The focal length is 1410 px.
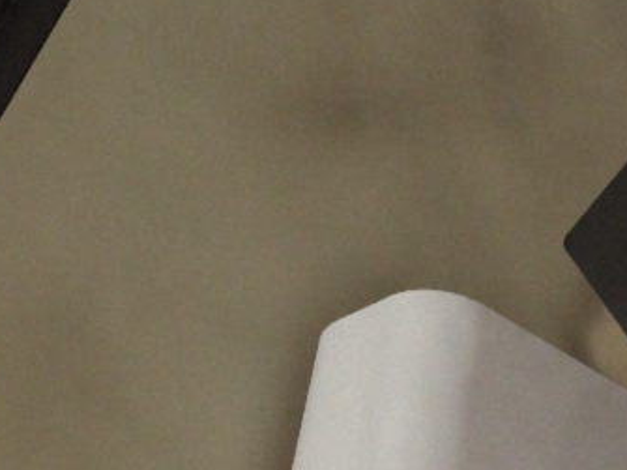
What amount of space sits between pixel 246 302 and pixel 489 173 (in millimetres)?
57

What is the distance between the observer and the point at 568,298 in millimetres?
226

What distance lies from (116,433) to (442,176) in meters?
0.074

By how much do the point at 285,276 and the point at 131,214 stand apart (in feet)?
0.080

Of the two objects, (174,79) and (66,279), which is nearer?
(66,279)

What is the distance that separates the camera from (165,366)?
0.566 feet

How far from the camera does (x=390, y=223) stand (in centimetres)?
20.6

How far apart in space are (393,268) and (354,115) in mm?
24

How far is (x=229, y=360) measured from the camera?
0.587 feet

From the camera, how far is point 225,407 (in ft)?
0.578

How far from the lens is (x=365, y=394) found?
16.7 cm

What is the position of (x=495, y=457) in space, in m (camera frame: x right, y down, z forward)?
(0.021, 0.025, 0.163)

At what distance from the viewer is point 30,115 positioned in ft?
0.563

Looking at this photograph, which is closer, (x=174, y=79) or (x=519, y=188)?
(x=174, y=79)

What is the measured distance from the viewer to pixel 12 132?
0.169m

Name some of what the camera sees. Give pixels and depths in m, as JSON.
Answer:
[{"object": "white charger", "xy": [474, 457], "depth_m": 0.161}]

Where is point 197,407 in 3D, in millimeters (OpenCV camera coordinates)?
(-14, 21, 174)
